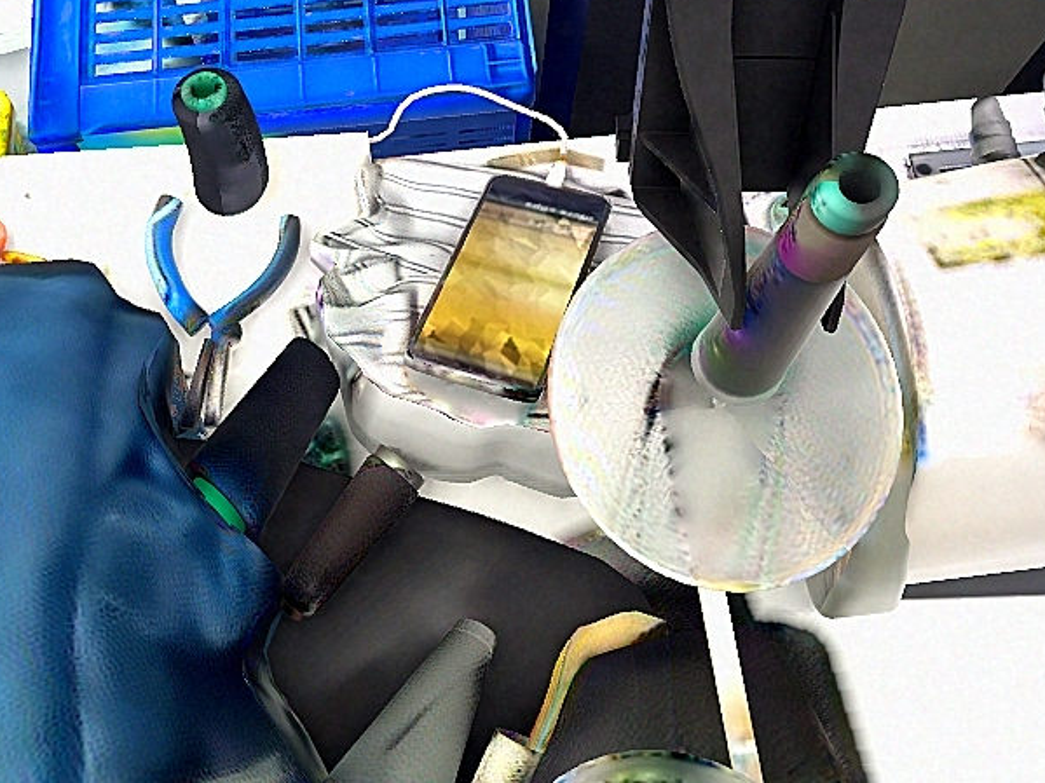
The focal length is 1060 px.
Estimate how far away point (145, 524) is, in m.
0.501
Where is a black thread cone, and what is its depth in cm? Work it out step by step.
Position in the image: (204, 95)
Edge pixels: (187, 150), (259, 130)
Apparent span = sqrt((259 - 187)^2 + (150 - 130)^2) = 75 px
Actual span: about 4.4 cm
Depth = focal length * actual span / apparent span = 1060 * 4.4 / 75 = 62.2 cm
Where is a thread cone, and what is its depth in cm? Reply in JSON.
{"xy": [867, 197], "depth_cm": 25.1}
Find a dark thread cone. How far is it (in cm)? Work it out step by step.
Position in the image: (337, 551)
Edge pixels: (288, 615), (404, 460)
Apparent span = sqrt((404 - 288)^2 + (615 - 460)^2) = 194 px
Actual span: about 9.9 cm
Depth = focal length * actual span / apparent span = 1060 * 9.9 / 194 = 54.1 cm
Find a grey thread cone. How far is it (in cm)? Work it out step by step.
Position in the image: (419, 710)
Edge pixels: (394, 695), (463, 753)
Apparent span = sqrt((463 - 394)^2 + (753 - 695)^2) = 90 px
Actual span: about 4.2 cm
Depth = focal length * actual span / apparent span = 1060 * 4.2 / 90 = 49.5 cm
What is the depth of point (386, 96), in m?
0.798
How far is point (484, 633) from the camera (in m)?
0.539
